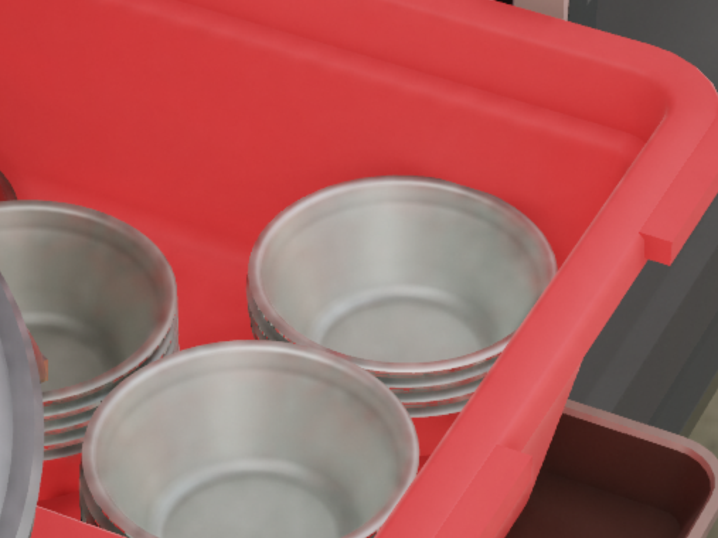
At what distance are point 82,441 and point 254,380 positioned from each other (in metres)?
0.087

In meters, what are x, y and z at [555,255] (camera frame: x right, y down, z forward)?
(0.096, -0.007, 1.621)

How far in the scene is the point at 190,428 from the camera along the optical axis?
4.948 feet

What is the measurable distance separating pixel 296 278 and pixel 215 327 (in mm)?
74

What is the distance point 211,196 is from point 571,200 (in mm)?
202

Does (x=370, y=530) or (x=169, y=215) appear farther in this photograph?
(x=169, y=215)

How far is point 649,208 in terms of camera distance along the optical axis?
1.483 metres

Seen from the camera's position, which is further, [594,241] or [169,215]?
[169,215]

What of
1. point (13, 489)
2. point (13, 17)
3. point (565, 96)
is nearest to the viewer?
point (13, 489)

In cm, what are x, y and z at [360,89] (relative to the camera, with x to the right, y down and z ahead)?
(0.1, -8.8, 162.8)

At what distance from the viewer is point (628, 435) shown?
5.539ft

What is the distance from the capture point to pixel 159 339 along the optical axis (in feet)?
4.991

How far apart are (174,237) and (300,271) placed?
0.120 metres

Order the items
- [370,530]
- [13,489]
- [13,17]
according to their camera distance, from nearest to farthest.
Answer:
[13,489], [370,530], [13,17]

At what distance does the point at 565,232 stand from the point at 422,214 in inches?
2.87

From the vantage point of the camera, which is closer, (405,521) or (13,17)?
(405,521)

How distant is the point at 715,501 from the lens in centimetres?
164.6

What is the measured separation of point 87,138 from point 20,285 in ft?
0.438

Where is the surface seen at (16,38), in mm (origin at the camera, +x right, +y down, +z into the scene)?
(-177, -119, 1707)

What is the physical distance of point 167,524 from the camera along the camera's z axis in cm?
149.1

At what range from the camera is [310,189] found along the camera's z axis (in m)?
1.668

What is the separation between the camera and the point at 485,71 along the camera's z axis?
63.11 inches

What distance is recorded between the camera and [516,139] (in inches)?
63.03
